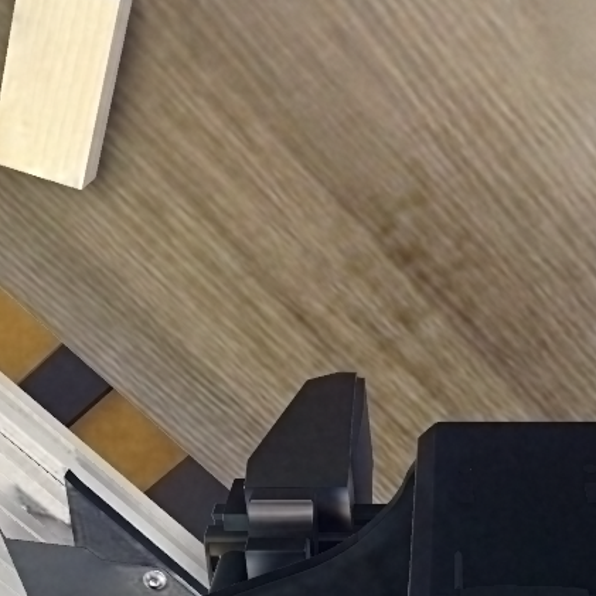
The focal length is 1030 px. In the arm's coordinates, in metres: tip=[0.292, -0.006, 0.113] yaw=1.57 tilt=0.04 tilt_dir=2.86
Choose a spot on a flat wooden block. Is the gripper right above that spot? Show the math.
Flat wooden block: at (71, 88)
Going straight down, the gripper lands at: (475, 215)
Offset right in the image ≈ -0.123 m
Offset up in the image ≈ 0.046 m
Image right, in the arm's axes = (cos(yaw), sin(yaw)) = (cos(1.57), sin(1.57)) = (0.001, 1.000)
Image up, in the arm's axes = (-sin(yaw), cos(yaw)) = (-1.000, 0.001)
Move = offset right × image right + offset up × image up = -0.123 × (0.001, 1.000) + 0.046 × (-1.000, 0.001) = (-0.046, -0.123) m
Target = tip + move = (0.292, -0.006) + (-0.046, -0.123) = (0.246, -0.129) m
Distance to move = √((-0.046)² + (-0.123)²) = 0.131 m
Lined up (within 0.02 m)? 0.131 ≥ 0.02, so no
